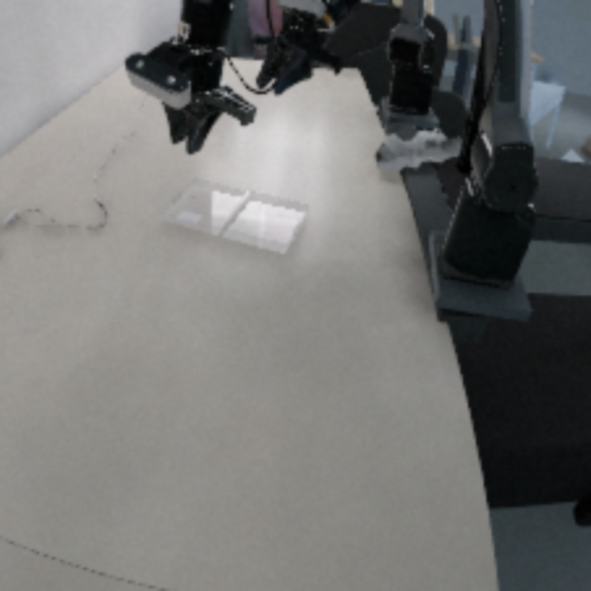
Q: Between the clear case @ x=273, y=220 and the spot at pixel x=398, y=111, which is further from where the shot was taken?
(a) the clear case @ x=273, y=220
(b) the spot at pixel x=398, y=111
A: b
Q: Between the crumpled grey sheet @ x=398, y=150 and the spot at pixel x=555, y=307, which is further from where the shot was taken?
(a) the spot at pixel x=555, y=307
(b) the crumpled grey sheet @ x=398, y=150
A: a
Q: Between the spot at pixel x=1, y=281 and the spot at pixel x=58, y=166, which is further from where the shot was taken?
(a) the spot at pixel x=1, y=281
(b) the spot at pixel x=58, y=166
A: b
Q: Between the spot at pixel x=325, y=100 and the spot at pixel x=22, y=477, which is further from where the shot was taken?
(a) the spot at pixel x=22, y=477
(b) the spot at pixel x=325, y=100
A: b
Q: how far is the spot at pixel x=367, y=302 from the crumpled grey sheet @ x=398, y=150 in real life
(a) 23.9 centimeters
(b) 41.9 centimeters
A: b
